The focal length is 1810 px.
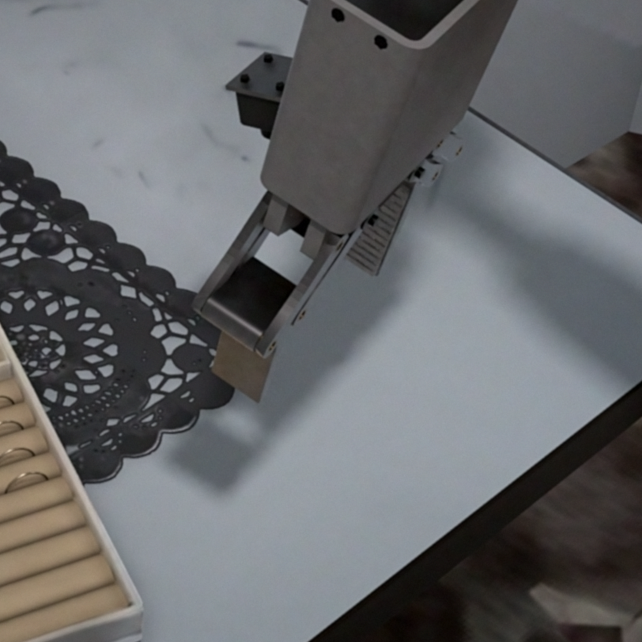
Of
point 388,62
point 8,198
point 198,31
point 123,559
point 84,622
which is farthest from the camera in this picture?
point 198,31

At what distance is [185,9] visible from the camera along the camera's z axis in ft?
3.579

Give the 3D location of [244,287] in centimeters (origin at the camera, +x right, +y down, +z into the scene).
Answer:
(-2.8, -1.2, 66.1)

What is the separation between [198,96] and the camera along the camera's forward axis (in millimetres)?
1031

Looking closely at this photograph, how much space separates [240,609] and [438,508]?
10.8 cm

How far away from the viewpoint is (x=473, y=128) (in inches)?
40.69

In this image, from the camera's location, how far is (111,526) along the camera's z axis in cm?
80.6

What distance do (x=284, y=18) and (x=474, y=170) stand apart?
0.171 meters

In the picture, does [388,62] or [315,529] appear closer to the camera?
[388,62]

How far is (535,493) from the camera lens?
0.872m

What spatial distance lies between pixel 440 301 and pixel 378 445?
0.350ft

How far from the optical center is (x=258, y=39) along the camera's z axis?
1.076 metres

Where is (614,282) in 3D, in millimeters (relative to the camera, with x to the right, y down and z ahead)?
(154, -20, 951)

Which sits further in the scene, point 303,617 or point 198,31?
point 198,31

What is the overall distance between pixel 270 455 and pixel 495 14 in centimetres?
28.7

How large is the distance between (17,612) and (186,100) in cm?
37.6

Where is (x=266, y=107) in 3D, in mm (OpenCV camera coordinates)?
(-20, -79, 671)

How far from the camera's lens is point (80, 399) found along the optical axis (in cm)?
85.6

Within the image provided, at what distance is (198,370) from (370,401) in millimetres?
85

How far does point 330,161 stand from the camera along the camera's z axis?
24.30 inches

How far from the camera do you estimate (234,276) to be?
664mm

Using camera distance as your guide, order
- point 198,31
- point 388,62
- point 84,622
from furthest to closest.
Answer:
point 198,31 → point 84,622 → point 388,62

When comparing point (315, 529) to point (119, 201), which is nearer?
point (315, 529)
